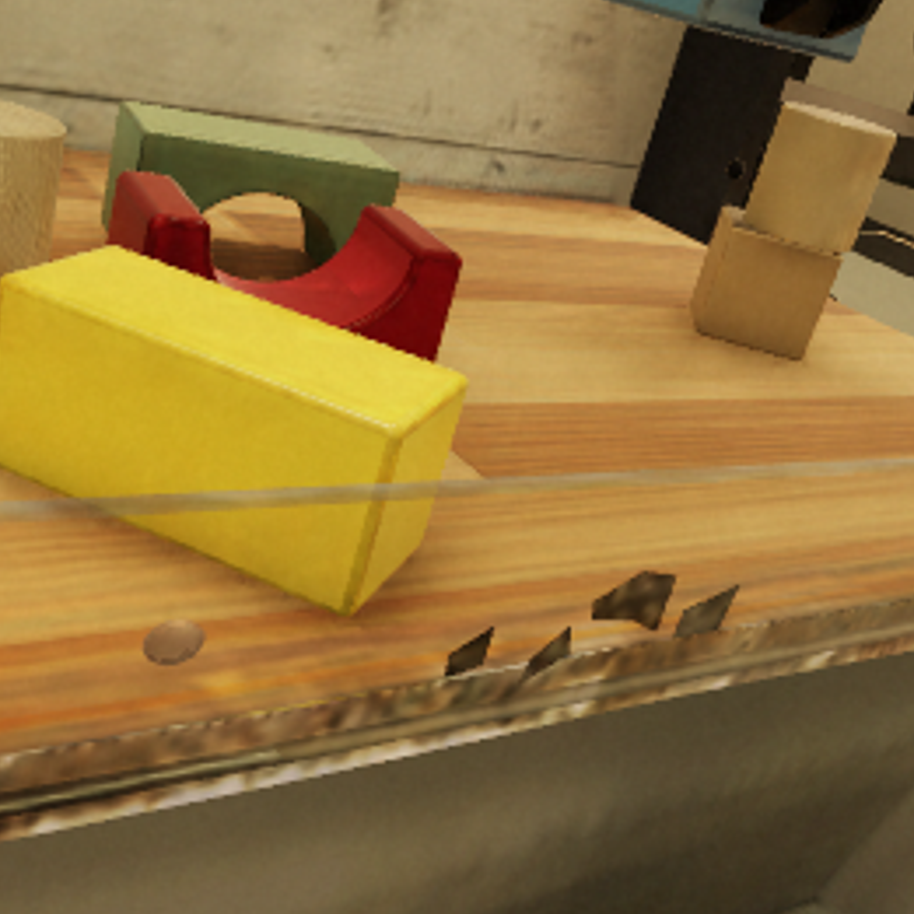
Prompt: Please work out how wide the plain wooden block located at (x=789, y=201) is.
A) 2.8 cm B) 0.6 cm C) 1.3 cm D) 6.0 cm
Response: A

Prompt: Guess how far the plain wooden block located at (x=789, y=201) is from the lens.
A) 32.2 cm B) 53.4 cm
Response: A

